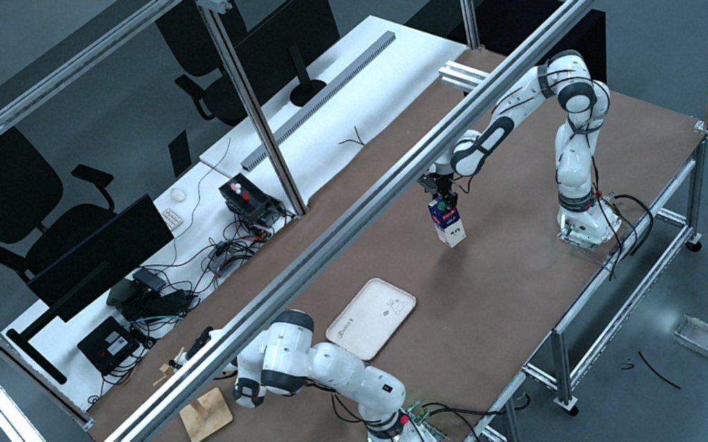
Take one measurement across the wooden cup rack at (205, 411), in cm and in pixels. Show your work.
True size: about 16.3 cm
Edges: (184, 426), (227, 405)
Apparent size = sqrt((227 - 184)^2 + (426 - 405)^2) = 48 px
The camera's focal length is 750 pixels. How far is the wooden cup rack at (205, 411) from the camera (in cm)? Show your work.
Depth = focal length * true size / apparent size = 750 * 16.3 / 48 = 254.7 cm
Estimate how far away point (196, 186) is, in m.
3.531
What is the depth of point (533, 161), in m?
3.057
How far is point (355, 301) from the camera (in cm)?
282.4
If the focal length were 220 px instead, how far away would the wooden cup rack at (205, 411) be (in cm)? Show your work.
Depth = focal length * true size / apparent size = 220 * 16.3 / 48 = 74.7 cm
